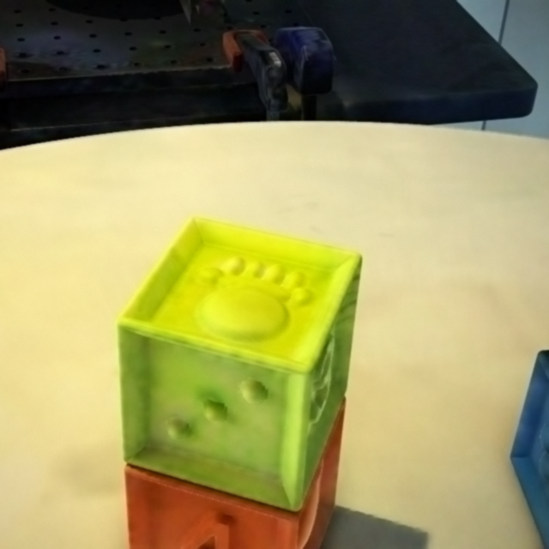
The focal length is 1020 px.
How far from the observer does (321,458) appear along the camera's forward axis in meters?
0.303

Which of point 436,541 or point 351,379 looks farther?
point 351,379

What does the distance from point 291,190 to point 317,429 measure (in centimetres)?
23.9

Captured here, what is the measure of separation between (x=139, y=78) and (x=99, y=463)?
0.383m

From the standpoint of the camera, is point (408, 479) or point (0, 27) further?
point (0, 27)

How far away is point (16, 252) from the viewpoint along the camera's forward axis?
1.547ft

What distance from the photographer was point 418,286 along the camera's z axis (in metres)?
0.464

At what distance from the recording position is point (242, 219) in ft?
1.648

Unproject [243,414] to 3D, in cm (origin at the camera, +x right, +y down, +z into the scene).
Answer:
(-0.8, 3.8, 27.5)

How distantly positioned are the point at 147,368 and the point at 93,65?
0.460 metres

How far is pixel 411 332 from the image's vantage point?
1.437 feet

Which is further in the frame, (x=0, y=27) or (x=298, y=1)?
(x=298, y=1)

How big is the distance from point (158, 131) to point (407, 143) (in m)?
0.140

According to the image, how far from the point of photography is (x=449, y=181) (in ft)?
1.773

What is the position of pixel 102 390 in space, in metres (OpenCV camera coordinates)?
(-0.068, 0.046, 0.400)

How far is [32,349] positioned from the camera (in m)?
0.418

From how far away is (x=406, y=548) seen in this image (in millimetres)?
345
